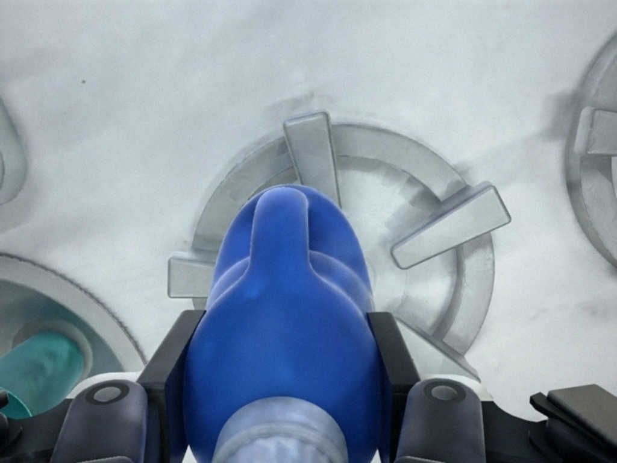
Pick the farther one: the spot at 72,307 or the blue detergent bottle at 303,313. the spot at 72,307
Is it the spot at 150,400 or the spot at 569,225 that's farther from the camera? the spot at 569,225
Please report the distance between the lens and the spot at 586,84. 20.7cm
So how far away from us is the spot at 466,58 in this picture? 20.7cm
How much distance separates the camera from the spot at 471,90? 21.0cm
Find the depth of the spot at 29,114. 21.2cm
